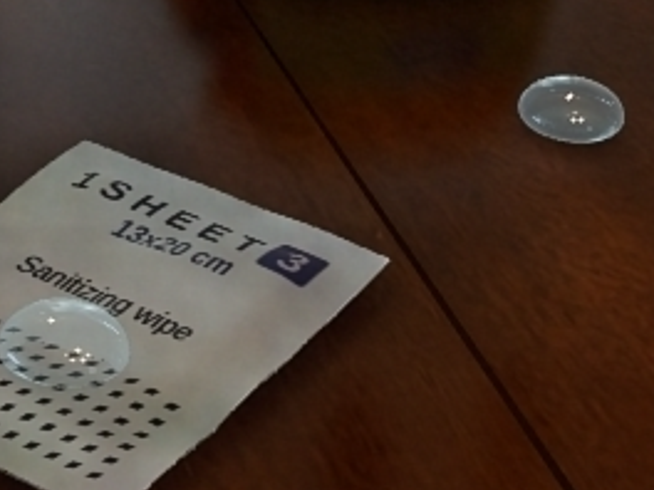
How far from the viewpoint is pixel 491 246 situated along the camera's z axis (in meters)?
0.34

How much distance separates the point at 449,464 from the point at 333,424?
1.9 centimetres

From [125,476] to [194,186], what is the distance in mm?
77

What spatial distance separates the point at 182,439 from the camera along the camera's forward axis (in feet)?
0.93

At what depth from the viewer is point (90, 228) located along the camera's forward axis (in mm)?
324

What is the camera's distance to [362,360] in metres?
0.31

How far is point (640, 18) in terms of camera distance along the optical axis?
423mm

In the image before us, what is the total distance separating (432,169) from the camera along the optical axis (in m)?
0.36

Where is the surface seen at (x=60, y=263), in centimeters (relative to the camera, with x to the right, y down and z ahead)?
(-4.3, 0.3, 31.5)

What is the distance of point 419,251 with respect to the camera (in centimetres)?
33.7

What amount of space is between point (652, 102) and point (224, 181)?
9.6 centimetres

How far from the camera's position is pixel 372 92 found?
1.257ft

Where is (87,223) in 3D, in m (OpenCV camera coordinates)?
(-0.040, -0.004, 0.325)

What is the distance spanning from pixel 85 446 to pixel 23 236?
0.179 ft
